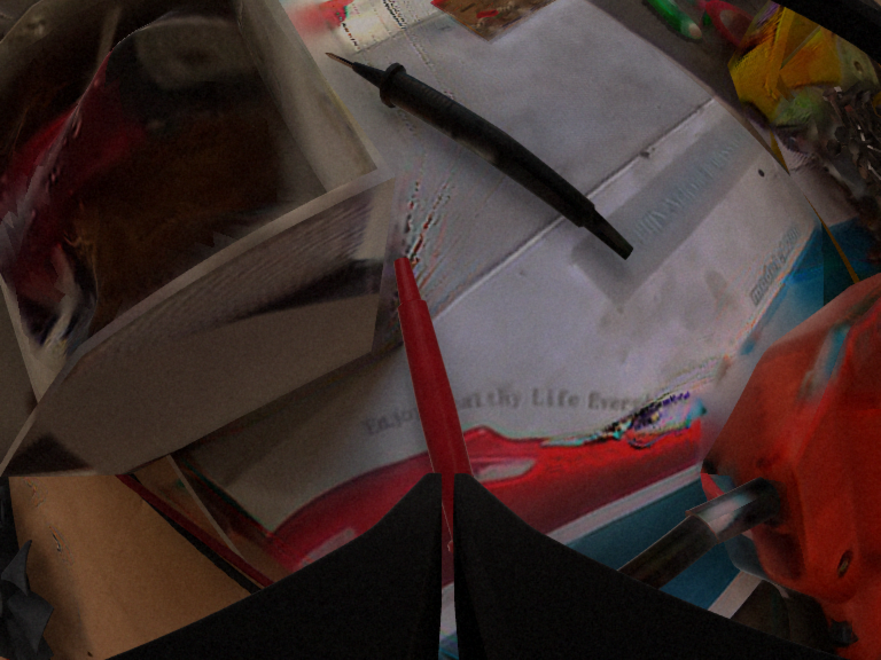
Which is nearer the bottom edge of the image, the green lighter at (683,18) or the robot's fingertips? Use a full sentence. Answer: The robot's fingertips are nearer the bottom of the image than the green lighter at (683,18).
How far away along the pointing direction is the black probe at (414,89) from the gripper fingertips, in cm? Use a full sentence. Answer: The axial distance from the jaws to the black probe at (414,89) is 9.1 centimetres.
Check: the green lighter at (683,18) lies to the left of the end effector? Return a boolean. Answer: false
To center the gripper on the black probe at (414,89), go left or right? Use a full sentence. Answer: Aligning the TCP with the black probe at (414,89) requires a shift to the left.
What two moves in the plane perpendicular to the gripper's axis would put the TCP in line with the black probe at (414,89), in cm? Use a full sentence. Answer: The sideways and vertical offset from the gripper's axis to the black probe at (414,89) is 1.1 centimetres to the left and 10.4 centimetres up.
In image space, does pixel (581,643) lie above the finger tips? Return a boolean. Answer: False.
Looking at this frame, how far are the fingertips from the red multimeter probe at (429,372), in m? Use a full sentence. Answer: Measured at the fingertips, my distance to the red multimeter probe at (429,372) is 0.049 metres.
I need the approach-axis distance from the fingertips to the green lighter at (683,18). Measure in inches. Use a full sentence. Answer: Ignoring sideways offset, the green lighter at (683,18) is ahead of the fingertips along the gripper's pointing direction by 6.1 inches.
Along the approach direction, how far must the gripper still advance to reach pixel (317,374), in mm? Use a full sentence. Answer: Along the gripper's pointing direction, pixel (317,374) lies ahead of the fingertips by 51 millimetres.
